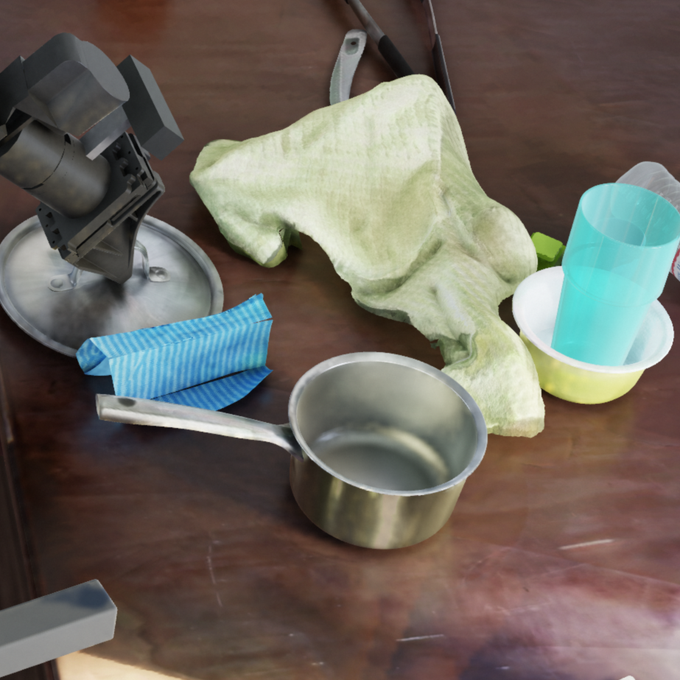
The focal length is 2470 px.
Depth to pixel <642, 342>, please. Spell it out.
Two hundred nine centimetres

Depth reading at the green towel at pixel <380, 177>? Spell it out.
Two hundred fifteen centimetres

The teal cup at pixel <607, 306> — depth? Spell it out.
Two hundred centimetres

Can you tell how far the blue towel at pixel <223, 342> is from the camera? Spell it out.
One hundred ninety-eight centimetres

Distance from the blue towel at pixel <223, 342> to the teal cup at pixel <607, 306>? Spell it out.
Thirty-one centimetres

